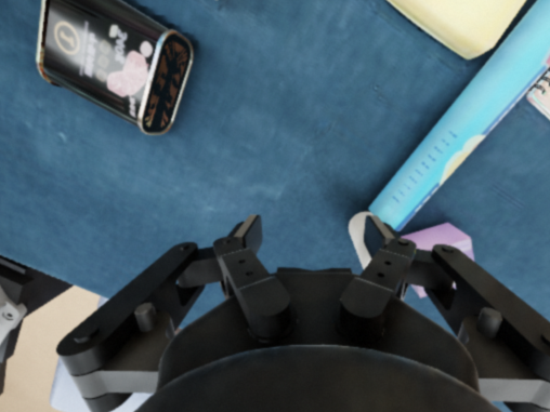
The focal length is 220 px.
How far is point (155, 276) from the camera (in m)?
0.083
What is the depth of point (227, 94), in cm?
23.7
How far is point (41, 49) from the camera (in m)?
0.182
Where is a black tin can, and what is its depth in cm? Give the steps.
Pixel: (103, 44)
Edges: (86, 99), (134, 8)
Apparent size = √((134 - 86)² + (99 - 8)²) = 103 px
Real size ≈ 9.1 cm
Distance from the camera = focal length · real size / apparent size = 220 · 9.1 / 103 = 19.4 cm
